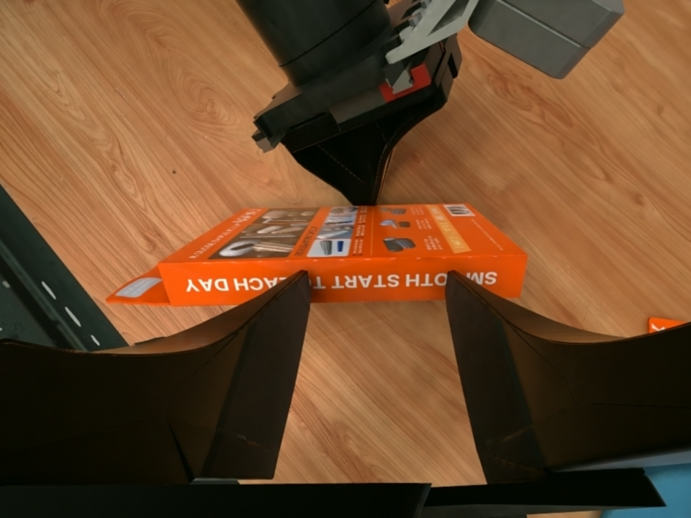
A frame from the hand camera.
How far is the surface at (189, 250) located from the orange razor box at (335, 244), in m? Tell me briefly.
Looks like 0.073 metres.
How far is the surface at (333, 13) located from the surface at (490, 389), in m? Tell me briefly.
Looks like 0.149 metres.
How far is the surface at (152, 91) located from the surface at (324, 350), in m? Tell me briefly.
Looks like 0.261 metres.
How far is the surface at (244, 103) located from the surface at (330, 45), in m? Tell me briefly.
Looks like 0.168 metres.
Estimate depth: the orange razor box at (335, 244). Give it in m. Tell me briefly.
The orange razor box at (335, 244) sits about 0.160 metres away.
